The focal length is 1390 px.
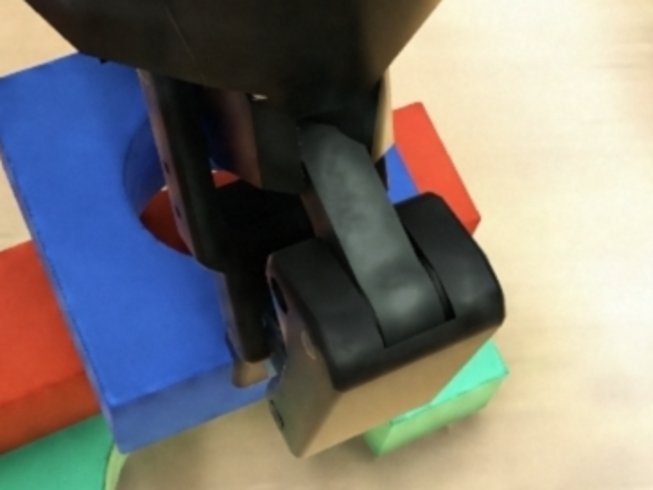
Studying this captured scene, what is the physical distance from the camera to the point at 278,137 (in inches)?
7.35

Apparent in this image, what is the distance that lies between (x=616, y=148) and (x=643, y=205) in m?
0.021

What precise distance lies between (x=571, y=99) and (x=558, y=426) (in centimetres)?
11.1

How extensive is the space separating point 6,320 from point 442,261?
0.548ft

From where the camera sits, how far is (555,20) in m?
0.464

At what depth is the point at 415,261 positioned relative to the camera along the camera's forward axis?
0.620ft

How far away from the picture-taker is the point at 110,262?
0.275 metres

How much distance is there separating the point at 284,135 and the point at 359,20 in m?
0.025

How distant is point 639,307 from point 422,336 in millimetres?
256

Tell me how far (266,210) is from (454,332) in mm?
50

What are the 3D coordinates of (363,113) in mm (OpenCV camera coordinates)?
(5, -18, 190)

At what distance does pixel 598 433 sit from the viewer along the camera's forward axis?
1.343 feet

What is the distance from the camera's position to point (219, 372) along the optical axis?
27.3 cm

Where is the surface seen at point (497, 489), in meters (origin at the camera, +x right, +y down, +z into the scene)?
(0.050, 0.071, 0.400)

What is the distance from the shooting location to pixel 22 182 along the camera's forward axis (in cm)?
28.0

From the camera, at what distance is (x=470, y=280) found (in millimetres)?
188

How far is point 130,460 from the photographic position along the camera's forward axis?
39.2 cm

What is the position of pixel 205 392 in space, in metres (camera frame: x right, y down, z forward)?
(-0.025, 0.030, 0.281)
